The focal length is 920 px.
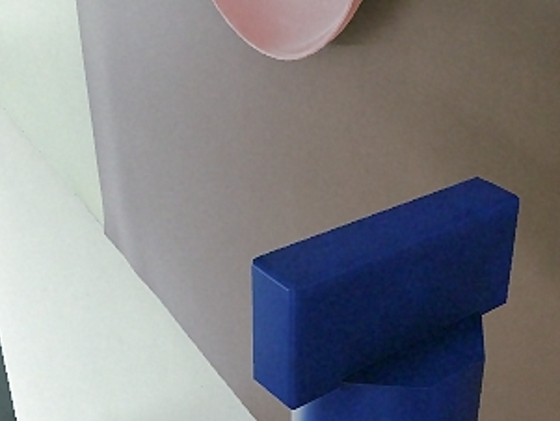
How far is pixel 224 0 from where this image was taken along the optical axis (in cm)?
52.0

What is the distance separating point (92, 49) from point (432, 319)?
0.707m

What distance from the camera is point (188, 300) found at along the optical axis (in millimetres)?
778

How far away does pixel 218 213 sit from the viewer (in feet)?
2.196

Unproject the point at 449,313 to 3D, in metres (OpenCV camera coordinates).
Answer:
(0.030, 0.018, 0.161)

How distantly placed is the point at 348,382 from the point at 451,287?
25 mm

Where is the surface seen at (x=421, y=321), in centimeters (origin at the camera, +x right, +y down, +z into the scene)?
(2.4, 1.9, 15.6)

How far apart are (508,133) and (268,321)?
10.00 inches

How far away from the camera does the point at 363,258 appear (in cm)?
14.2

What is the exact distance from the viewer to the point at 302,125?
20.71 inches

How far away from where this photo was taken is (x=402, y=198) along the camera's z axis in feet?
1.495

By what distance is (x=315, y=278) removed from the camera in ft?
0.451

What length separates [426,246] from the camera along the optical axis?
0.149 metres
